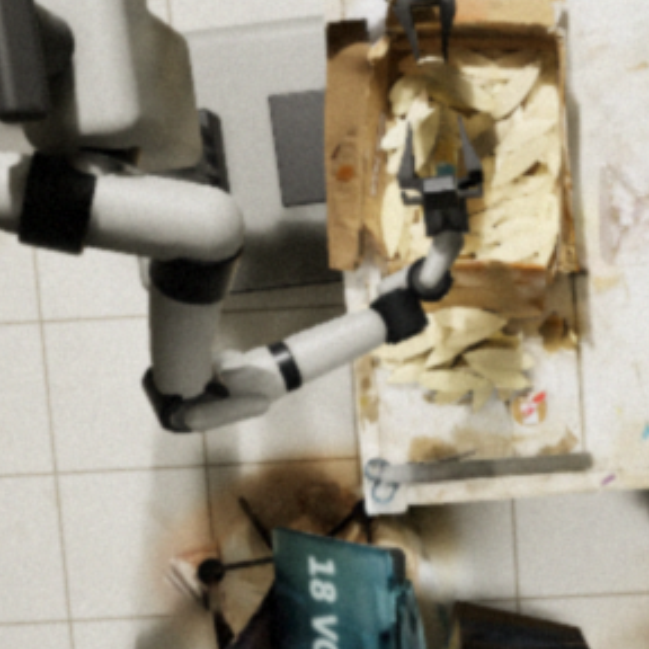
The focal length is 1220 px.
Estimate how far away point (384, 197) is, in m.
1.781
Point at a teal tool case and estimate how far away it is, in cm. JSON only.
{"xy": [359, 629], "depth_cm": 211.6}
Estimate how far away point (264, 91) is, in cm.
219.5
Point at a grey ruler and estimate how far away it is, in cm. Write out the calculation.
Location: (559, 465)
Edges: (378, 475), (592, 461)
Size in the image = √((592 - 378)² + (475 - 461)²) = 214 px
Real size ≈ 32.3 cm
Depth = focal length · real size / size in the image = 1220 · 32.3 / 214 = 184.1 cm
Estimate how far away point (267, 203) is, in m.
2.219
